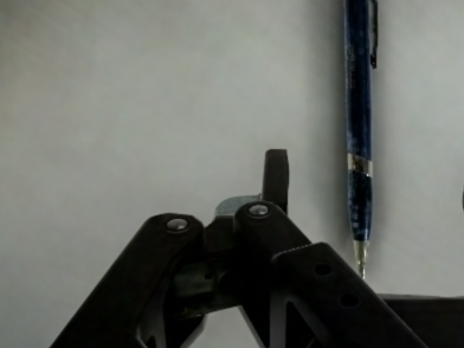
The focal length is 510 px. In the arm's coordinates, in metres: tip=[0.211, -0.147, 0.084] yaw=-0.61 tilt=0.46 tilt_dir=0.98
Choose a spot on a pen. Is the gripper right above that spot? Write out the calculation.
Pen: pixel (359, 146)
Spot straight below the gripper: (356, 171)
Gap right in the image ≈ 0.001 m
Gap up in the image ≈ 0.011 m
Image right, in the arm's axes = (cos(yaw), sin(yaw)) = (cos(-0.61), sin(-0.61)) = (0.820, -0.573)
Image up, in the arm's axes = (-sin(yaw), cos(yaw)) = (0.573, 0.820)
Move = gap right × image right + gap up × image up = 0.001 × (0.820, -0.573) + 0.011 × (0.573, 0.820) = (0.007, 0.008) m
Target = tip + move = (0.211, -0.147) + (0.007, 0.008) = (0.218, -0.139) m
Distance to move = √(0.007² + 0.008²) = 0.011 m
Lined up (within 0.02 m)? 0.011 < 0.02, so yes
